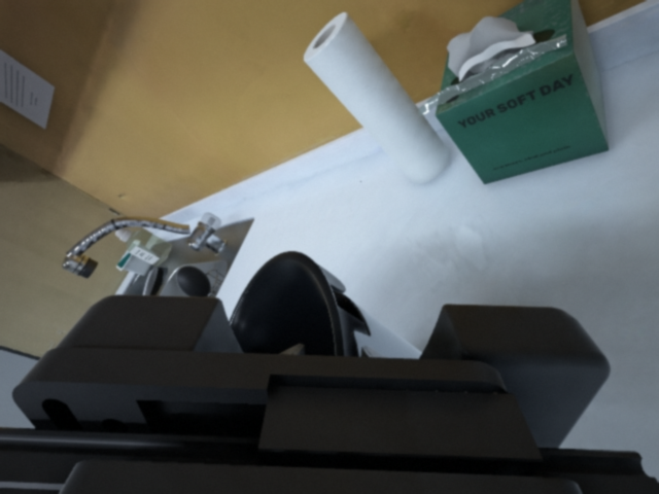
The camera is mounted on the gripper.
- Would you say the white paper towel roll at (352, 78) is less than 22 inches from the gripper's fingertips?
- yes
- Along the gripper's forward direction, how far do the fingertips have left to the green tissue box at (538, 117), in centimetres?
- 22.7 centimetres
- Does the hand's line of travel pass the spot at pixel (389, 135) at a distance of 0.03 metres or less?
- no
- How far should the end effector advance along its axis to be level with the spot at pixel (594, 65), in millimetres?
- 289 millimetres
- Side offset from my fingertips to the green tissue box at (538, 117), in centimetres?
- right by 17.9 centimetres
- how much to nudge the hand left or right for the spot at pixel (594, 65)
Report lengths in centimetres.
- right by 25.0 centimetres
